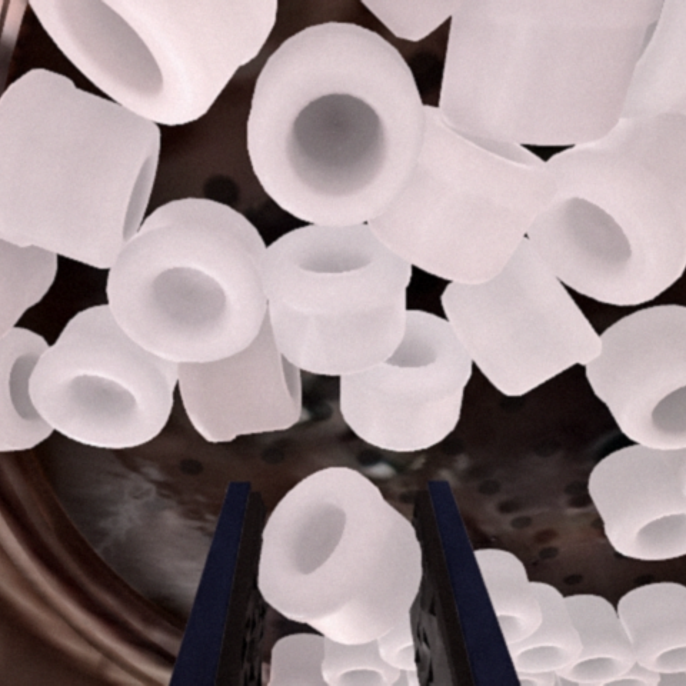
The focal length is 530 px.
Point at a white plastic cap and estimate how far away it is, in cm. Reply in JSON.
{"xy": [340, 590], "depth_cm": 7.3}
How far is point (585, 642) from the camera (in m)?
0.15
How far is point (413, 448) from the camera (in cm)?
9.3
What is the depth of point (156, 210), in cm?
8.5
